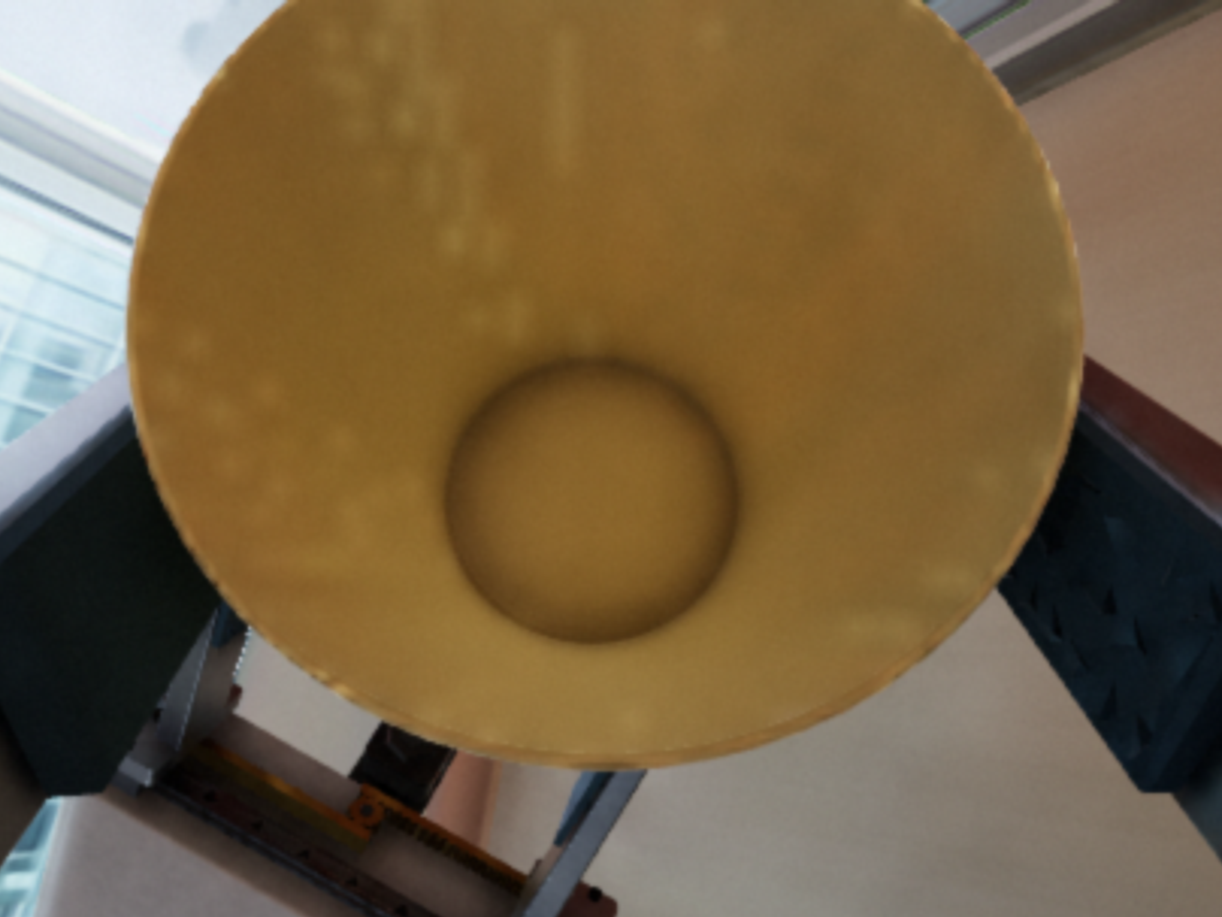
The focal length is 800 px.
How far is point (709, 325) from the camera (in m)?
0.125
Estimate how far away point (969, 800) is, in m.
0.410
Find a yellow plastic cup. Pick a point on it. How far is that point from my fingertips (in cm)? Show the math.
Where the fingertips would meet: pixel (598, 374), depth ≈ 9.6 cm
Yellow plastic cup: pixel (754, 467), depth ≈ 13.2 cm
Ahead = object depth - fingertip depth = 13.2 - 9.6 = 3.6 cm
Right of the fingertips ≈ 2.7 cm
Down from the fingertips ≈ 1.0 cm
Total distance = √(ahead² + right² + down²) = √(3.6² + 2.7² + 1.0²) = 4.6 cm
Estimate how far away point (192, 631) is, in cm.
7.0
